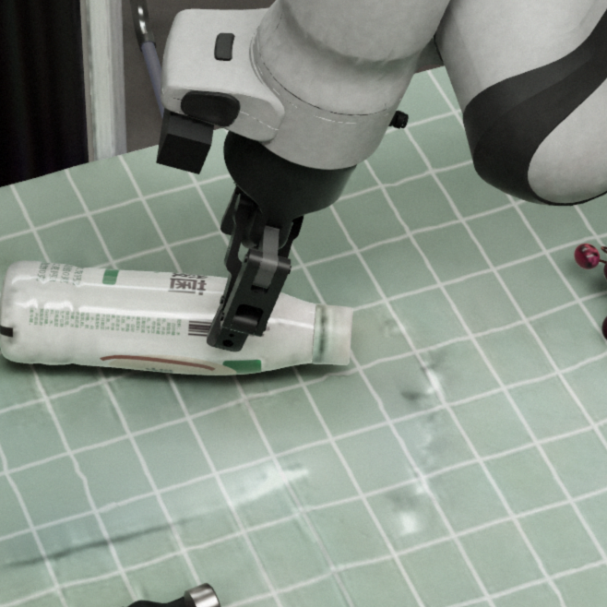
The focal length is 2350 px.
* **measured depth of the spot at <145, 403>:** 1.5 m.
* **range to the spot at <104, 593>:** 1.4 m.
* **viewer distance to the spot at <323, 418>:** 1.5 m.
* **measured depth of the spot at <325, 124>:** 1.3 m.
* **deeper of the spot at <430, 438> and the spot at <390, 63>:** The spot at <430, 438>.
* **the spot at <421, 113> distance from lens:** 1.6 m.
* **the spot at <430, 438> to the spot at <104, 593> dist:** 0.2 m.
